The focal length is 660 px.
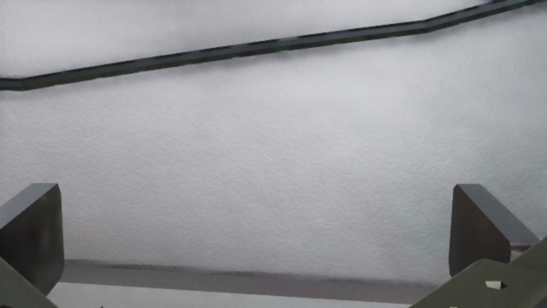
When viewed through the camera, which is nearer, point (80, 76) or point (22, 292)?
point (22, 292)

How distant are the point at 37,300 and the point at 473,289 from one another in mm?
49

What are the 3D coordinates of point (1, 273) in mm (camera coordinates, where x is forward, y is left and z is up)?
(79, 33, -14)

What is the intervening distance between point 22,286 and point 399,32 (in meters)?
0.16

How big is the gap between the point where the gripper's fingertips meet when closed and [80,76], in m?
0.09

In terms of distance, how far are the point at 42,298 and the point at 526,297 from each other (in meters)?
0.05

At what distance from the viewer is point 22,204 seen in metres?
0.13

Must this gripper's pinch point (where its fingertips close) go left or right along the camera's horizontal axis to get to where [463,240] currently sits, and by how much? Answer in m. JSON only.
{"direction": "right", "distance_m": 0.044}

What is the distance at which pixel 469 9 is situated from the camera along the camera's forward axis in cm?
20.8

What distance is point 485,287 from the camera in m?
0.08

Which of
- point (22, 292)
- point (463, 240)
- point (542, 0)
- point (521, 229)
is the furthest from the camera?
point (542, 0)

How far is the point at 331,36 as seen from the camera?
0.21 metres

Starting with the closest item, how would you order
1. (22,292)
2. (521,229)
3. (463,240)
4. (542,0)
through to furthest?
(22,292) < (521,229) < (463,240) < (542,0)

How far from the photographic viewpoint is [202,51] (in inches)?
8.40

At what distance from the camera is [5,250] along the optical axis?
0.12 m

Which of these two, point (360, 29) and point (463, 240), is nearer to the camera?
point (463, 240)

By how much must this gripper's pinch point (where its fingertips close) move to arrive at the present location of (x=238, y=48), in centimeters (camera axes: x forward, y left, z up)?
(5.3, 0.7, 4.8)

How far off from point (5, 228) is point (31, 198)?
1.6 cm

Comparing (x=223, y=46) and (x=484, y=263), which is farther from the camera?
(x=223, y=46)

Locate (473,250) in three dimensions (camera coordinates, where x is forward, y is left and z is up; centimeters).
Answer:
(12.9, -3.9, -1.9)

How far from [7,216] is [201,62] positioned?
106 mm

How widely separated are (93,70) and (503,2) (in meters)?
0.13

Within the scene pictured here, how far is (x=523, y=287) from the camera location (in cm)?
7.6

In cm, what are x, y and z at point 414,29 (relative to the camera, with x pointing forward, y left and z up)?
(20.9, -4.5, 4.0)

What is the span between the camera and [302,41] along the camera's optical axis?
0.693 ft

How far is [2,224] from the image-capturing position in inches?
4.55

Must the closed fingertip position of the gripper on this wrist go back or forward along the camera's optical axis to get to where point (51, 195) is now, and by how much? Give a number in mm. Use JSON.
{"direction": "back", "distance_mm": 21}
